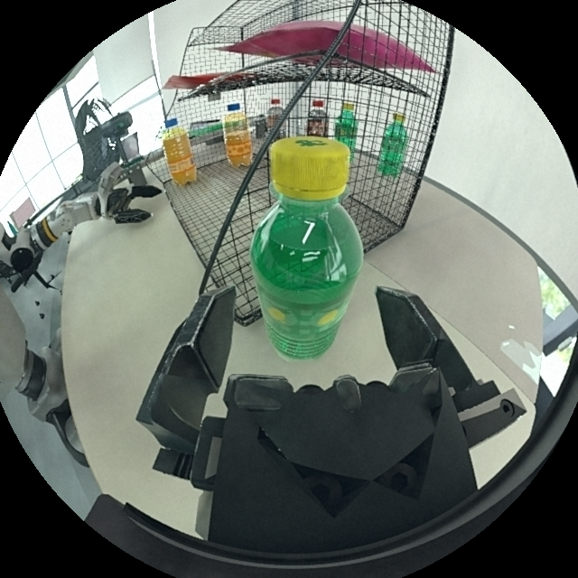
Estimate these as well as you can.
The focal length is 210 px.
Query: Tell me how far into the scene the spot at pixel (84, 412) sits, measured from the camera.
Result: 129 millimeters.
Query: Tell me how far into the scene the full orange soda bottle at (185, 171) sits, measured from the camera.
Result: 384 millimeters.
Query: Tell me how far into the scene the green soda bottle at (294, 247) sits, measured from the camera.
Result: 81 millimeters.
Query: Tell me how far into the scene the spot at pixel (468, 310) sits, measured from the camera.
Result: 200 millimeters.
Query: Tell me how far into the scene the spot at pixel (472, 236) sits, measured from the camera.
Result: 295 millimeters.
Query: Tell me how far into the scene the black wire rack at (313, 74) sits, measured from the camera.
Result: 69 millimeters.
